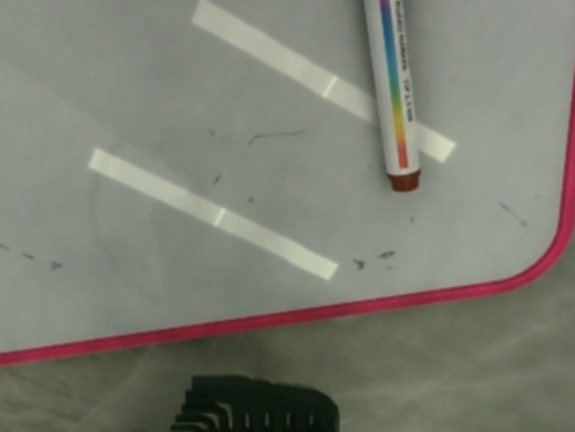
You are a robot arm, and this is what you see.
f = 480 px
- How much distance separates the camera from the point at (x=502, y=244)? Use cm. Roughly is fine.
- I'd say 18cm.
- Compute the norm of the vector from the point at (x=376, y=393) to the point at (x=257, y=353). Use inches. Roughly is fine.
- roughly 2in
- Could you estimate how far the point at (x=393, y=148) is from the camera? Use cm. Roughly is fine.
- It's about 15cm away.
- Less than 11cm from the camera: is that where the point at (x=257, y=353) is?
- Nope
